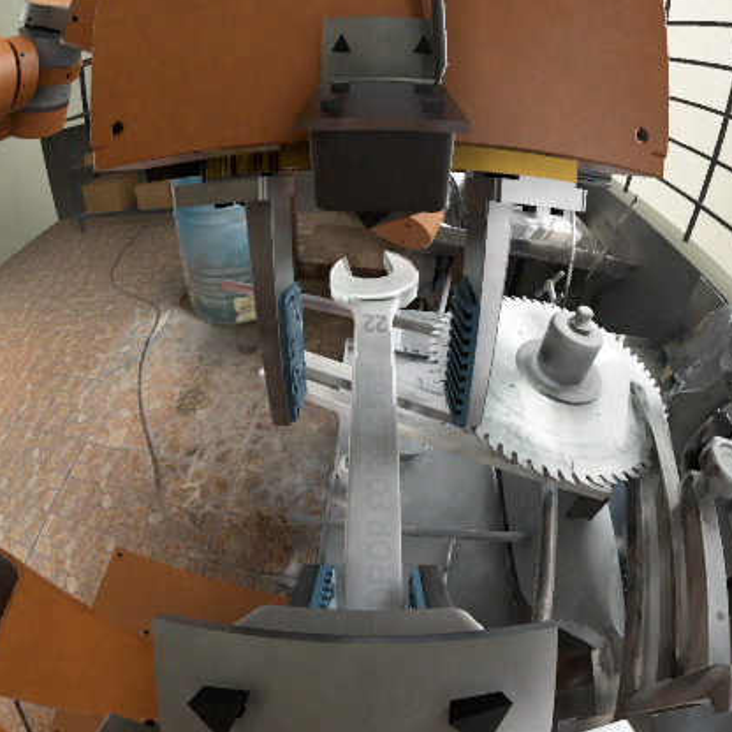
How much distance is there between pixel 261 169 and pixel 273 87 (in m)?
0.028

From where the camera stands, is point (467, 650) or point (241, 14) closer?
point (467, 650)

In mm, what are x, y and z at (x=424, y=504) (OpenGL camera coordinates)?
(76, -180, -507)

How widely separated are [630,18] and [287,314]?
0.130 m

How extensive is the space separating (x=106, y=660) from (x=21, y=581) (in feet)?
0.652

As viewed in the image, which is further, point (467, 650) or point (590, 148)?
point (590, 148)

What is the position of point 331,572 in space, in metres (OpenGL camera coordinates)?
(-0.010, -0.057, -0.103)

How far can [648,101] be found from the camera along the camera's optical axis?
73mm

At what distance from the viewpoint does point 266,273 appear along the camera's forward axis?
108mm

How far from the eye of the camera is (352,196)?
6.6 cm

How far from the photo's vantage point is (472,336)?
115 mm

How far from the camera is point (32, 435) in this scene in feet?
4.505

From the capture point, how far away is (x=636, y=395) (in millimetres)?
274

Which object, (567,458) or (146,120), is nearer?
(146,120)

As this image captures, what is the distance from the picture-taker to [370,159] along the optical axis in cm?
6.0

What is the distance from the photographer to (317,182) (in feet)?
0.210

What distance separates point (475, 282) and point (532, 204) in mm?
29
